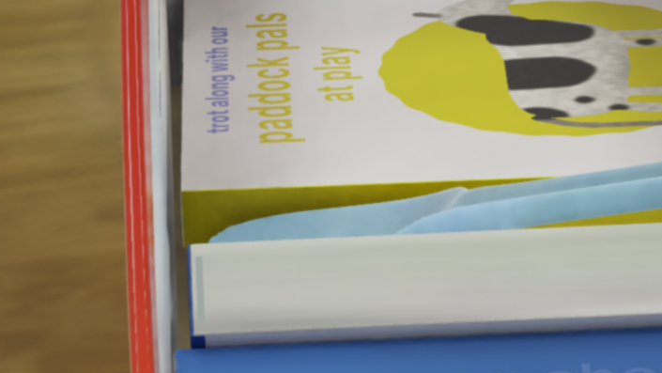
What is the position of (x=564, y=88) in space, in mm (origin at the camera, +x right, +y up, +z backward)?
(36, 15, -603)

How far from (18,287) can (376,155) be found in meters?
0.073

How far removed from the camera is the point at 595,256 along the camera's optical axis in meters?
0.453

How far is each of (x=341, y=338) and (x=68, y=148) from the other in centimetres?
21.2

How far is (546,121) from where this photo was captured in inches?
23.24

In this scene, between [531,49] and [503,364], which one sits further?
[531,49]

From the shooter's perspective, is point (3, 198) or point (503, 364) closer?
point (503, 364)

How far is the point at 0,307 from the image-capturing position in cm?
61.6

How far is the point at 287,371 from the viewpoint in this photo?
1.469 feet

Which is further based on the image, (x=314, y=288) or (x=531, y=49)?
(x=531, y=49)

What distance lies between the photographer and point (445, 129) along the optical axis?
58.9 cm

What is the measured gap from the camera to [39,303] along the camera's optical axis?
0.617 m

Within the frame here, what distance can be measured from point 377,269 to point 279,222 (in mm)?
110

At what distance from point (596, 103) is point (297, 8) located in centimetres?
6.5

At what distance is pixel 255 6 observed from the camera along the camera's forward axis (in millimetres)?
641

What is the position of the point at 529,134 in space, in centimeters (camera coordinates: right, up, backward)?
(3.0, 0.8, -58.6)

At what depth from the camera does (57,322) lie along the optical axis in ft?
2.010

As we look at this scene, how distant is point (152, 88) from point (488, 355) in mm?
106

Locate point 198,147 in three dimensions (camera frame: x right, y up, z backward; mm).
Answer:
(-20, 6, -585)

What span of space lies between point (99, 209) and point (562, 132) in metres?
0.091

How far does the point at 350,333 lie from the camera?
0.449 metres

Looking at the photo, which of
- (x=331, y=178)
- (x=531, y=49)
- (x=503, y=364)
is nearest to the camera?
(x=503, y=364)

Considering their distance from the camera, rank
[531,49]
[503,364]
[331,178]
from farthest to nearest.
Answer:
[531,49] > [331,178] > [503,364]
